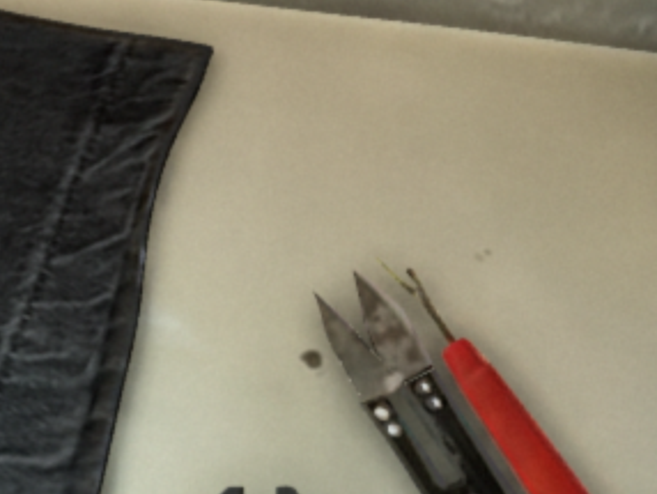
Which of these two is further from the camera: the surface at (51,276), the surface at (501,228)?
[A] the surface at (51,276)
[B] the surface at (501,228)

B

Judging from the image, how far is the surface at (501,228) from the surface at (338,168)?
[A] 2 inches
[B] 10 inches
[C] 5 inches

A

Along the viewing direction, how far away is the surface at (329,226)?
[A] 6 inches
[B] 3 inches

A

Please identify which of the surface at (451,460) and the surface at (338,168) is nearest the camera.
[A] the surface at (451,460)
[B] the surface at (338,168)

A

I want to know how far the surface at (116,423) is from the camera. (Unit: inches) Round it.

5 inches

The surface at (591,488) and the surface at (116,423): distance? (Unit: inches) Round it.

5 inches

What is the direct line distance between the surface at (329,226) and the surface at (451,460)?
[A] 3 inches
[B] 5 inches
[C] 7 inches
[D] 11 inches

A

